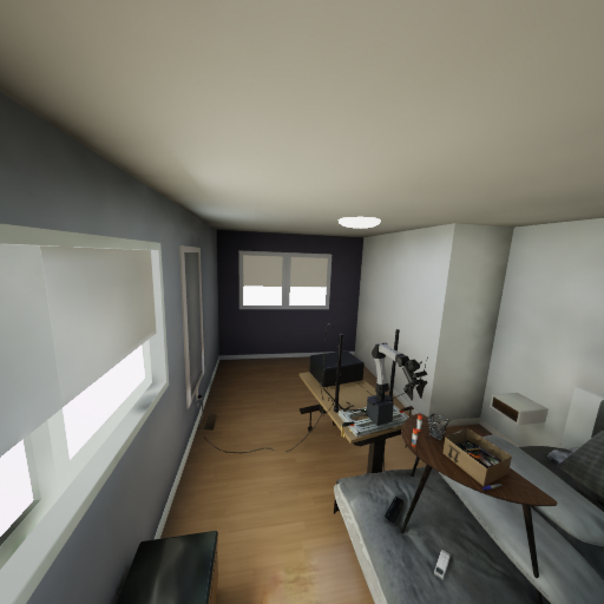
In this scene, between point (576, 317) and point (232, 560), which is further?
point (576, 317)

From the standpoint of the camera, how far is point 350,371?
2604 mm

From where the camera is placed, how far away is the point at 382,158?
3.442 ft

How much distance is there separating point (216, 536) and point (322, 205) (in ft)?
7.569

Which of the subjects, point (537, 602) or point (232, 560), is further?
point (232, 560)

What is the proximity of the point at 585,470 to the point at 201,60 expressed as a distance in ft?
9.643

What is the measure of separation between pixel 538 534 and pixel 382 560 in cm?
82.7

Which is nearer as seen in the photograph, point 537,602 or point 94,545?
point 94,545

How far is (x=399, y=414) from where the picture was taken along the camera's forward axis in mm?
2102

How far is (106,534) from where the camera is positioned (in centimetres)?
119.7

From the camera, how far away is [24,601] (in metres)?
0.746

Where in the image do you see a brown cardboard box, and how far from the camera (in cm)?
(503, 470), 128.7 cm

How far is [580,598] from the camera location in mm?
1131

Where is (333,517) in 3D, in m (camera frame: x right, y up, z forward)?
(0.249, -1.713, 2.035)

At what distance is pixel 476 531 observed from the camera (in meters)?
1.497

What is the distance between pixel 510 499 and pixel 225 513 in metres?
1.941

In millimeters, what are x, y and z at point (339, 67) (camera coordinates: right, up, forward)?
(81, 509, 556)

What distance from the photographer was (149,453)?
1.676 m
